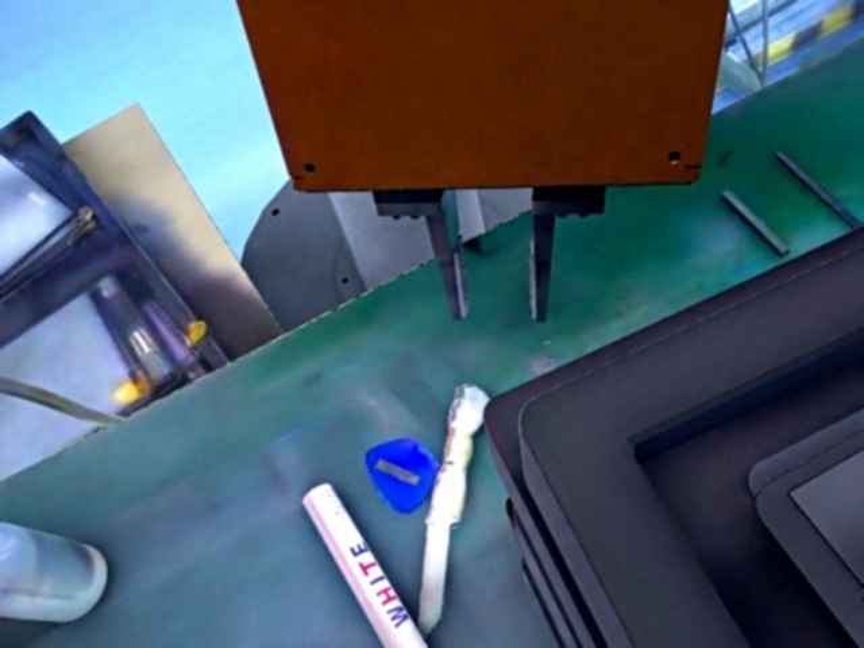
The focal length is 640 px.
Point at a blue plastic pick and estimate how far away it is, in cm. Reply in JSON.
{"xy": [397, 498], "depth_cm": 32.7}
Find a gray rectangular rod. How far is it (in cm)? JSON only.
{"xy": [741, 212], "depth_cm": 37.2}
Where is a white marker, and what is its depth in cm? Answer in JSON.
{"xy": [380, 594], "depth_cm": 29.3}
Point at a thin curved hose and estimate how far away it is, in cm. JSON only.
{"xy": [39, 394], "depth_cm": 33.4}
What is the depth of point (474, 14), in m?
0.203
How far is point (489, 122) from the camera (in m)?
0.226
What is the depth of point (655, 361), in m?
0.128
